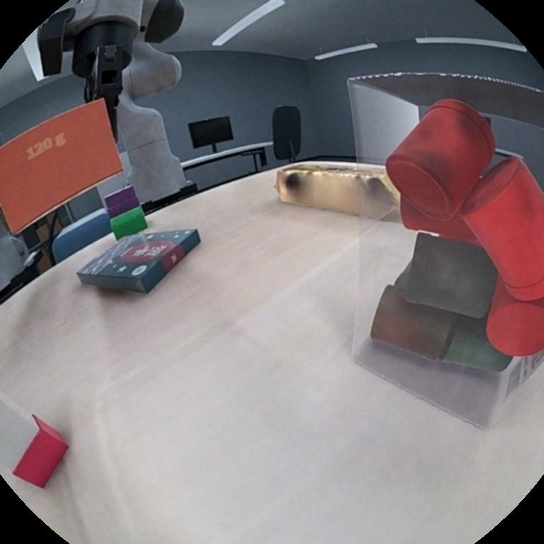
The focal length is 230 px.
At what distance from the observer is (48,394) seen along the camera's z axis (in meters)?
0.10

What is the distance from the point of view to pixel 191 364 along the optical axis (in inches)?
4.67

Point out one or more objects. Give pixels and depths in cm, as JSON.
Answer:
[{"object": "purple toy block", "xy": [126, 200], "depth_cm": 34.8}, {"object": "dark teal box", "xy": [134, 254], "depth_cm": 22.4}, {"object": "gold snack packet", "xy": [324, 185], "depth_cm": 26.5}]

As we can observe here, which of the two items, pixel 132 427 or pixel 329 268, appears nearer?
pixel 132 427

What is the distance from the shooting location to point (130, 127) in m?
0.40

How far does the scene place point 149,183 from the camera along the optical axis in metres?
0.48

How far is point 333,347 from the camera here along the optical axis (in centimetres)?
11.5

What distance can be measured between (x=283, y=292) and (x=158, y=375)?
0.320 ft

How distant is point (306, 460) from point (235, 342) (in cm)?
7.6

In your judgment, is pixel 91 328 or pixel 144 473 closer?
pixel 144 473

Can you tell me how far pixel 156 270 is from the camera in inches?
7.64

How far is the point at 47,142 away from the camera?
0.245 ft

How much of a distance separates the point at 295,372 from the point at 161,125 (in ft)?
1.97

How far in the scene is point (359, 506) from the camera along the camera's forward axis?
4.8 cm

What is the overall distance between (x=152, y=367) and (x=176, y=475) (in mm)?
67

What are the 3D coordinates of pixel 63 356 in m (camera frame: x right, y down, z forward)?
(-0.172, 0.070, 0.129)

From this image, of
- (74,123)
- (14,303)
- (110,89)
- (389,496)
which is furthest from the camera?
(14,303)

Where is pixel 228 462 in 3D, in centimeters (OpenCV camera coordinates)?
(-1.8, 7.8, 7.2)
